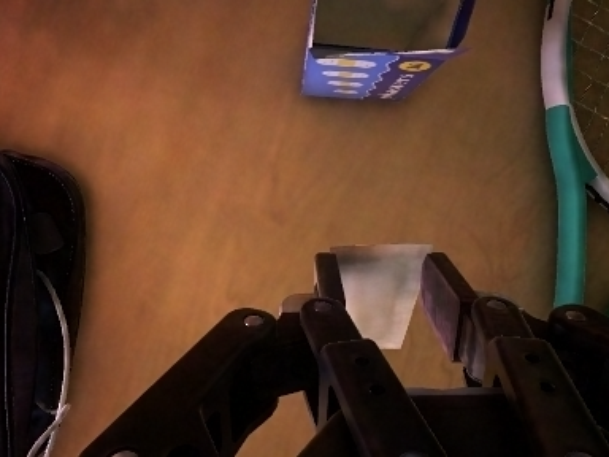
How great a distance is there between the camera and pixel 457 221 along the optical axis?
34.5 cm

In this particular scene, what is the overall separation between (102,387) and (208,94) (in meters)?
0.225

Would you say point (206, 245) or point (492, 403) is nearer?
point (492, 403)

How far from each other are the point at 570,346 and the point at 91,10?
350 mm

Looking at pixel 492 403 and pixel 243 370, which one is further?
pixel 243 370

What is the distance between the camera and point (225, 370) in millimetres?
100

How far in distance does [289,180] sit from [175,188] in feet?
0.269

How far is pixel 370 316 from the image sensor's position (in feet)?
0.674

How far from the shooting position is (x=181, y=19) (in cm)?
32.9

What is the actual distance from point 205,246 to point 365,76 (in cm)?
16.1

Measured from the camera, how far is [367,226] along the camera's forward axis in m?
0.342

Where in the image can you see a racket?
(587, 175)

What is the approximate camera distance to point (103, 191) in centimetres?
33.3

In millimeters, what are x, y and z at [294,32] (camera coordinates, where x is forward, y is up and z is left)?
(333, 139, 7)

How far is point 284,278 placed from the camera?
34.1 cm

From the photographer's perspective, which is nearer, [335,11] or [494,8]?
[335,11]

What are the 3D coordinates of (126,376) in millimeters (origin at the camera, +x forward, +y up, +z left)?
(340, -108, 130)

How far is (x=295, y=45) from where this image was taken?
0.333 m
